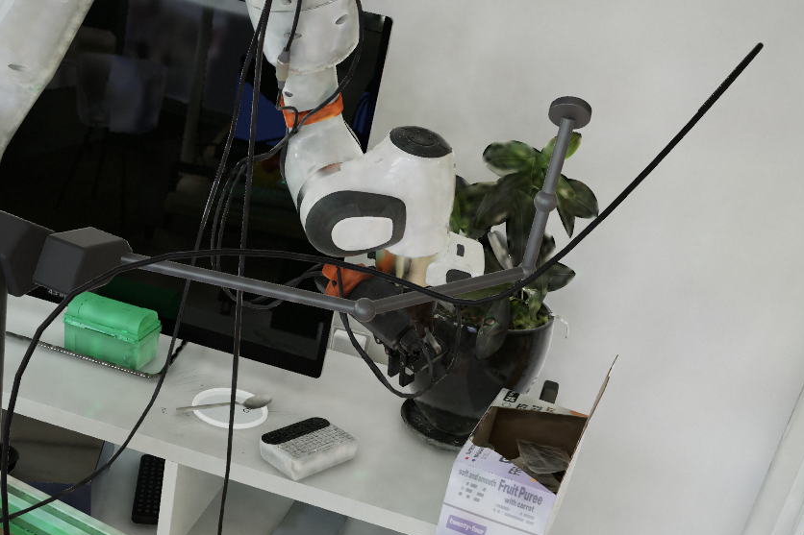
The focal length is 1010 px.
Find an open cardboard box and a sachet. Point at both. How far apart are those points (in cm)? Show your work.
Open cardboard box: pixel (505, 526), depth: about 131.6 cm
Sachet: pixel (533, 460), depth: about 142.0 cm
Gap across the image: about 9.5 cm
Depth gap = 142.0 - 131.6 = 10.4 cm
Total distance = sqrt(gap across the image^2 + depth gap^2) = sqrt(9.5^2 + 10.4^2) = 14.1 cm
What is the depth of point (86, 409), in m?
1.528
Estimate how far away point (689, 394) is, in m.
1.815
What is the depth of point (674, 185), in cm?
167.5
